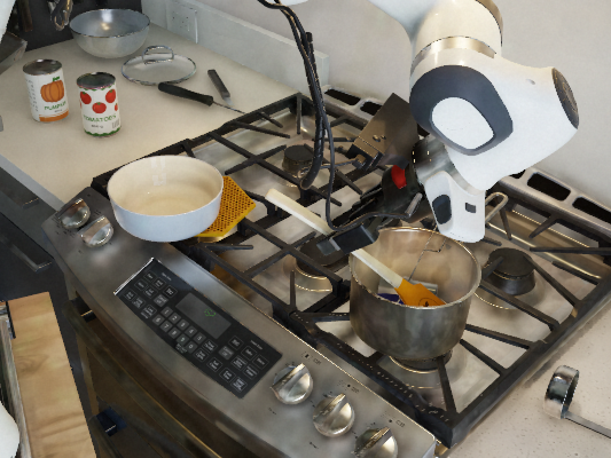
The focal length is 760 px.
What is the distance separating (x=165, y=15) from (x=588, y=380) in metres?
1.439

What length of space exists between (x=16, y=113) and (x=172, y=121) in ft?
1.088

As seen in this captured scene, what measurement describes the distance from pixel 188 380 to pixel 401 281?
0.317 metres

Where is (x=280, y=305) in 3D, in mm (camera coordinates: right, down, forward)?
(-36, 107, 1064)

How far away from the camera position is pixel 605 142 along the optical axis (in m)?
1.264

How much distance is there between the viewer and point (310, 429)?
936mm

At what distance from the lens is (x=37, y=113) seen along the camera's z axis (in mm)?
1558

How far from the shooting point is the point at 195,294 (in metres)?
1.116

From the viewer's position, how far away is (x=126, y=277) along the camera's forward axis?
116.2 cm

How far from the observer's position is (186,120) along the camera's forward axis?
1.597 meters

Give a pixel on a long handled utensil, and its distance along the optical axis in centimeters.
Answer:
[558,395], 93.1 centimeters

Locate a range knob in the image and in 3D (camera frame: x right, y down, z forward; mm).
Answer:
[292, 385], at (-16, 198, 957)

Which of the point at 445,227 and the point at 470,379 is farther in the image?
the point at 470,379

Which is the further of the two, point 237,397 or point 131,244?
point 131,244

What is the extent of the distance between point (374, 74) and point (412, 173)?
29.42 inches

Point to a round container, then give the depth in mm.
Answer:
(183, 210), 1229 mm

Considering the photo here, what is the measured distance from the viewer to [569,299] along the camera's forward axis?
1.098m

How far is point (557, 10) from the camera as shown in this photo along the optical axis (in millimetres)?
1232

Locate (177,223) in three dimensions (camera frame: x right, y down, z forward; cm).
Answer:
(-19.0, -0.8, 112.0)

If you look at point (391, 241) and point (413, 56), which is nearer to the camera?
point (413, 56)
